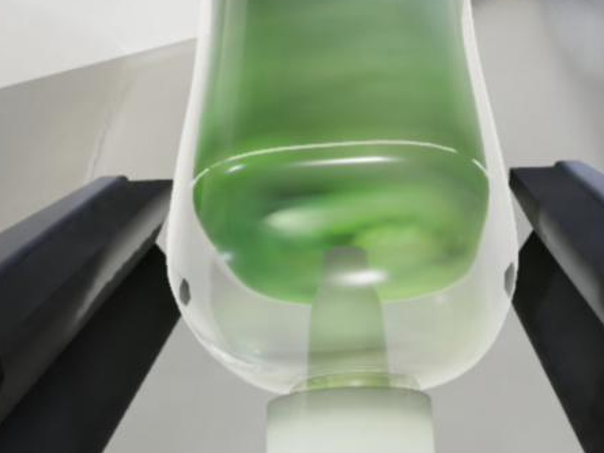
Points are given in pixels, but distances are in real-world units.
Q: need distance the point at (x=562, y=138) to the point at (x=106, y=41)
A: Estimated: 45.9 cm.
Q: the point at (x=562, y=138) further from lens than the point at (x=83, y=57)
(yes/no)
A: no
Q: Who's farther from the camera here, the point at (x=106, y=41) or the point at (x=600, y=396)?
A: The more distant is the point at (x=106, y=41).
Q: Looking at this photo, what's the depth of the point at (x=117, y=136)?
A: The point at (x=117, y=136) sits about 59.6 cm away.
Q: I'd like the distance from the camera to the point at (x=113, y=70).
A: 66.3 cm.
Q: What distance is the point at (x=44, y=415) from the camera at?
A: It's about 7.0 cm away.
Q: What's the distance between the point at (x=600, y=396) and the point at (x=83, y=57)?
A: Roughly 68.9 cm in a straight line.
